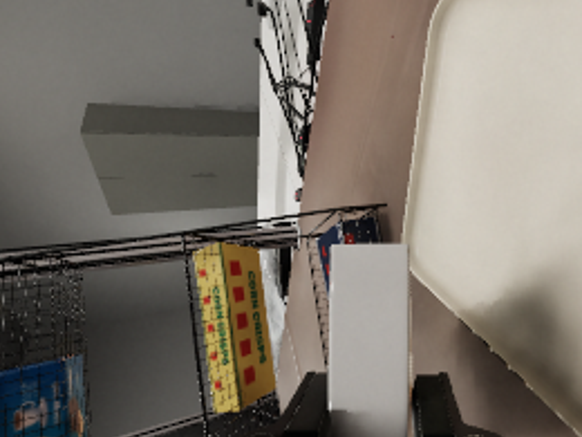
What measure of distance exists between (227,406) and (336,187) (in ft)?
1.21

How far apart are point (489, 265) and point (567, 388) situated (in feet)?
0.33

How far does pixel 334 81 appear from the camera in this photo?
23.10 inches

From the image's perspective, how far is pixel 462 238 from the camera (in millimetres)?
279

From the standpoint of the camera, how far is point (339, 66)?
56.0 cm

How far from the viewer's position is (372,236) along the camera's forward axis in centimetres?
42.7

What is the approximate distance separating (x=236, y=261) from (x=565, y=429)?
0.40 metres

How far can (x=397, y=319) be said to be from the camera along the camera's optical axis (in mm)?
140

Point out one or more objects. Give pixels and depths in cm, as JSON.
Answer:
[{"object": "white food box", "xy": [359, 337], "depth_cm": 14.1}]

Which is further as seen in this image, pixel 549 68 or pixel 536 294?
pixel 536 294

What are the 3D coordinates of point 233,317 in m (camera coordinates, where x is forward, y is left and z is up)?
(0.458, 0.057, -0.122)

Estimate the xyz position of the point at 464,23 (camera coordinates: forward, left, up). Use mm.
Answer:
(257, -145, 161)

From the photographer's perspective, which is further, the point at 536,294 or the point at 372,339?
the point at 536,294

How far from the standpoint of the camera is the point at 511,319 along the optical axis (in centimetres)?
22.7

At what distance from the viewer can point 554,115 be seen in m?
0.18

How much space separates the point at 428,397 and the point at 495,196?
17.7 centimetres

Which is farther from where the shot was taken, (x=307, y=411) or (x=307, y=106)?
(x=307, y=106)

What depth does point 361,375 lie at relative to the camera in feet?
0.44
